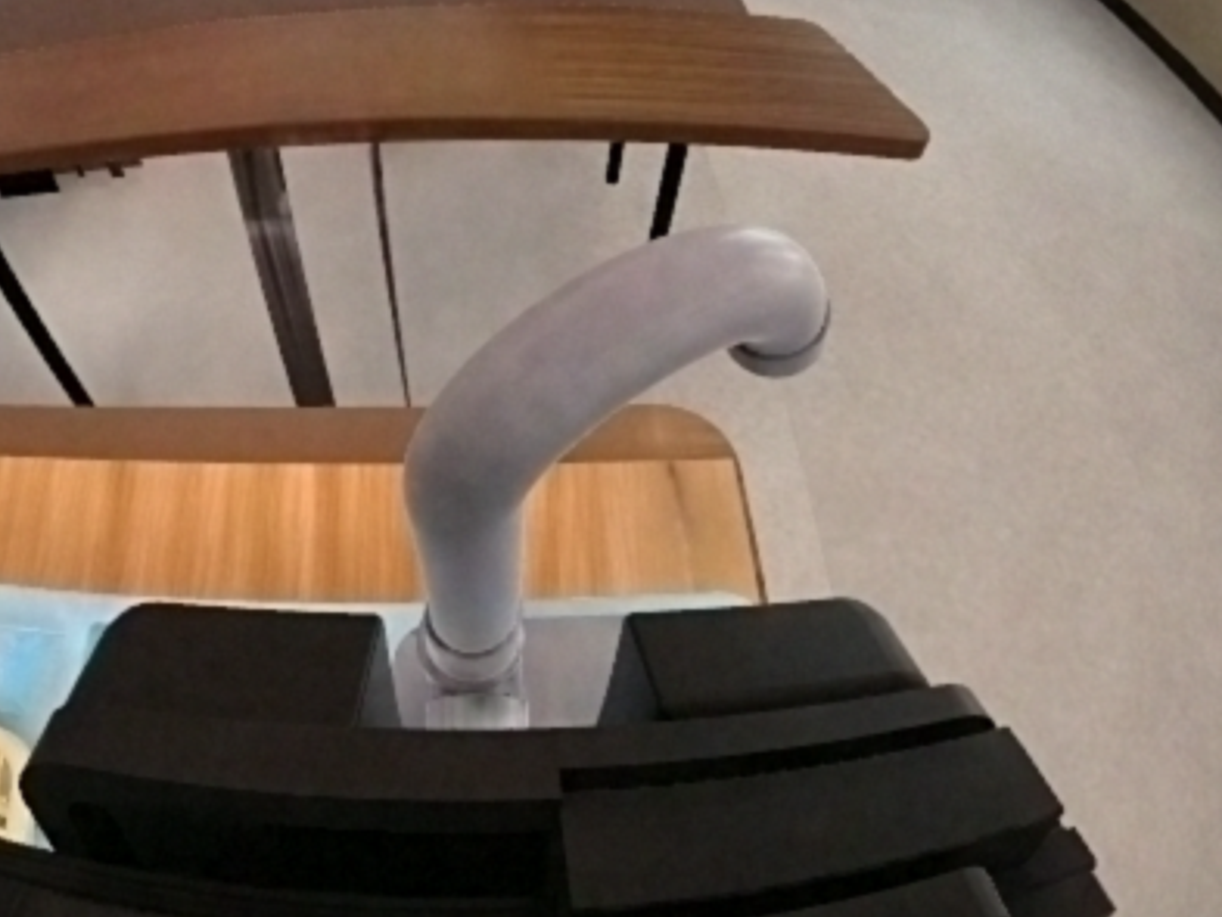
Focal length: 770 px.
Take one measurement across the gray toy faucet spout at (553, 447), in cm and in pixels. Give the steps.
True span ≈ 8.0 cm
Opposite edges: (423, 577), (773, 230)
Span in pixels = √((773 - 423)² + (577 - 230)²) = 493 px
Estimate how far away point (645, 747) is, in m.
0.04
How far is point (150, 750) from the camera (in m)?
0.04
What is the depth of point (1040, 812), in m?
0.03
